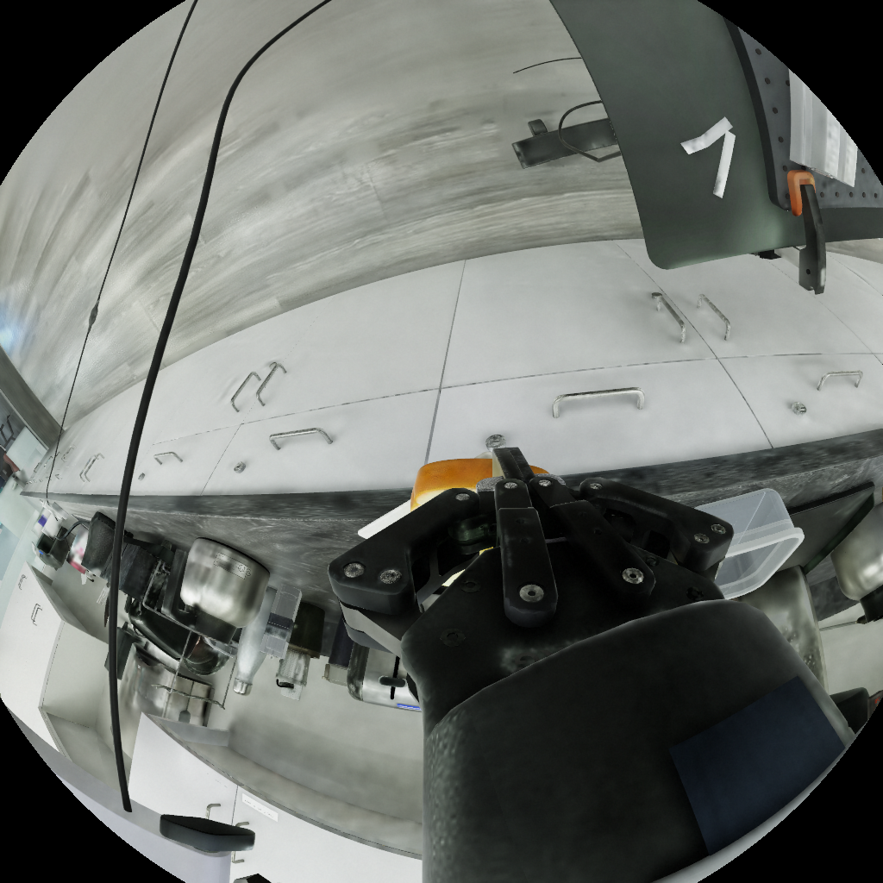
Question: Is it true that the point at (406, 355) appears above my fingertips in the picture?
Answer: Yes.

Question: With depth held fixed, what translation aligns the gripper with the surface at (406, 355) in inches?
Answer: Go 3.2 inches left and 0.1 inches up.

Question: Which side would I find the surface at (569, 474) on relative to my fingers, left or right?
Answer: That's right.

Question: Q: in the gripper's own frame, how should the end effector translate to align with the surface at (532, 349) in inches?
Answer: Correction is 4.2 inches right and 0.9 inches up.

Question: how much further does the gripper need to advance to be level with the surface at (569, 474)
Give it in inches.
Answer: Looks like 5.1 inches.

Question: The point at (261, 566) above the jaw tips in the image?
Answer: No.

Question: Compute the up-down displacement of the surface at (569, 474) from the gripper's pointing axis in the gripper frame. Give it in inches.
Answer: 2.8 inches down in the wrist view.

